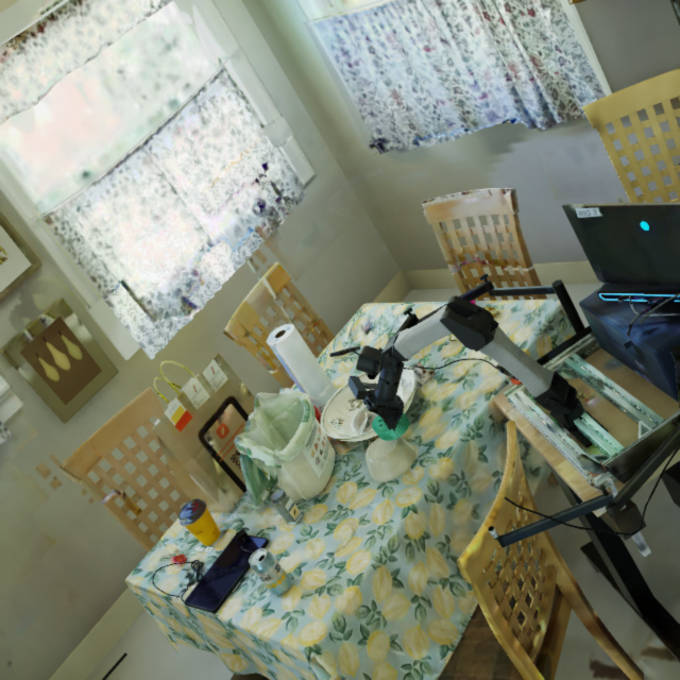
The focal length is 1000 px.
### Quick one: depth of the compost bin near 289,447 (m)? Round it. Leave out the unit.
2.8

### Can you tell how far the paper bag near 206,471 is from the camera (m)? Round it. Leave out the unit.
3.0

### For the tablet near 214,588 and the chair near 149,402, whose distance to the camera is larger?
chair

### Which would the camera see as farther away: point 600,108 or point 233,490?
point 600,108

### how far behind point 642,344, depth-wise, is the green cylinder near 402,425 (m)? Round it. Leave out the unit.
0.4

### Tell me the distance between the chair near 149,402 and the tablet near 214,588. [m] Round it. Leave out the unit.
1.0

